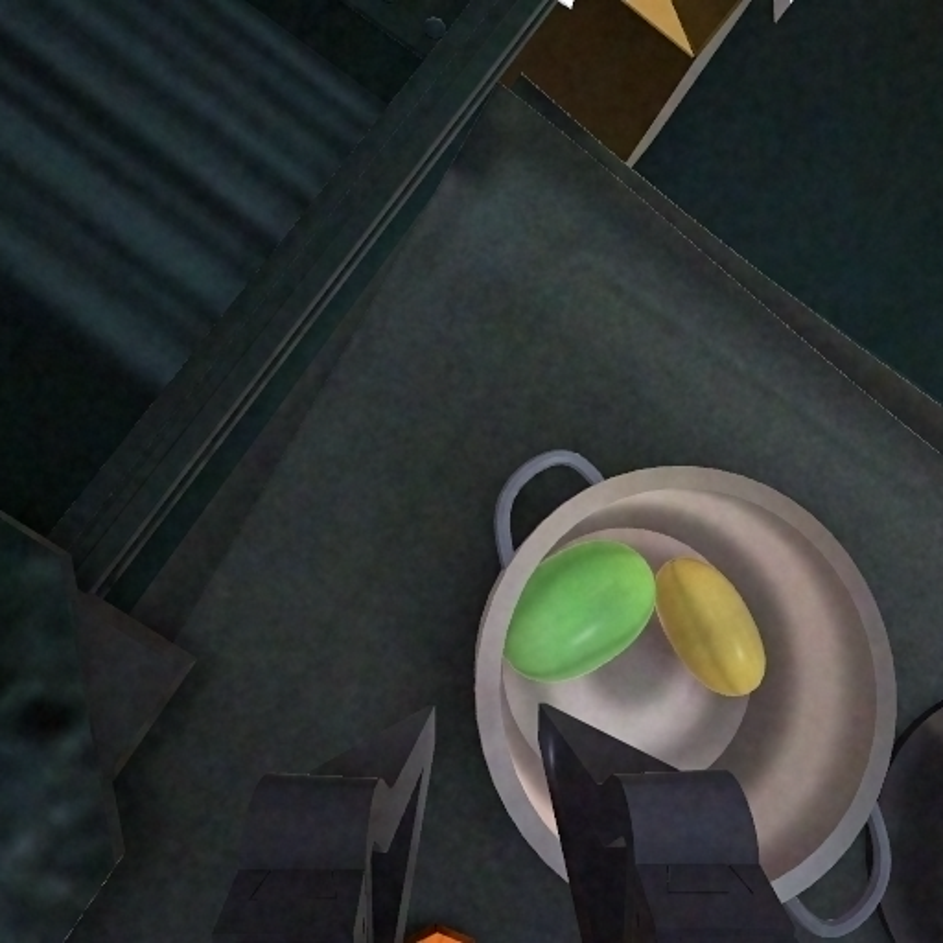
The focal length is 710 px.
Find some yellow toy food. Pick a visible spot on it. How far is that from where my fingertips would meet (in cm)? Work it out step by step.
Where the fingertips would meet: pixel (485, 732), depth ≈ 17.9 cm
Yellow toy food: pixel (698, 628), depth ≈ 22.2 cm
Ahead = object depth - fingertip depth = 22.2 - 17.9 = 4.3 cm
Right of the fingertips ≈ 6.8 cm
Down from the fingertips ≈ -1.6 cm
Distance = √(ahead² + right² + down²) = √(4.3² + 6.8² + (-1.6)²) = 8.2 cm
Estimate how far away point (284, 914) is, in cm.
9.9
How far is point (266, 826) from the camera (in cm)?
10.9
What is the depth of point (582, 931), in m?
0.14
